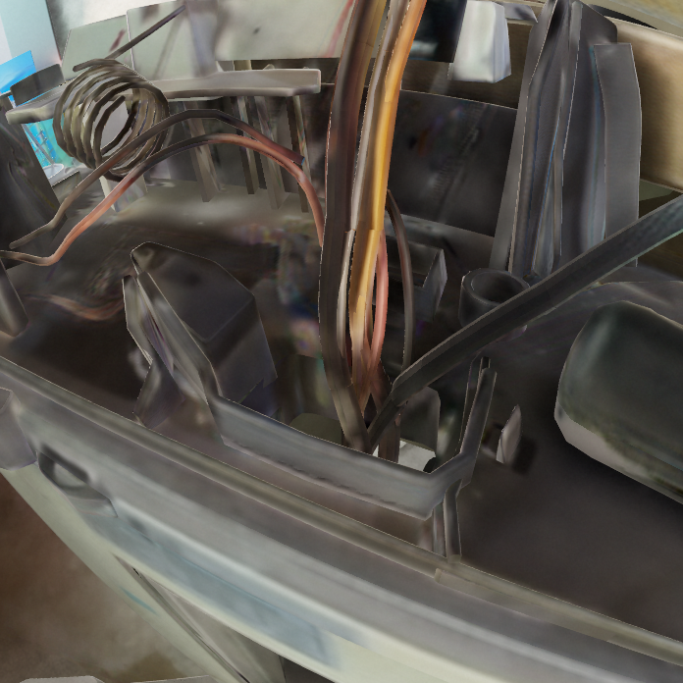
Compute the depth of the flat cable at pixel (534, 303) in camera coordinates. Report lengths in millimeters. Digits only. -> 71
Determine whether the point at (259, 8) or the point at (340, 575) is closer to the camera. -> point at (340, 575)
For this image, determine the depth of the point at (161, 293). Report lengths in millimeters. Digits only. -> 89
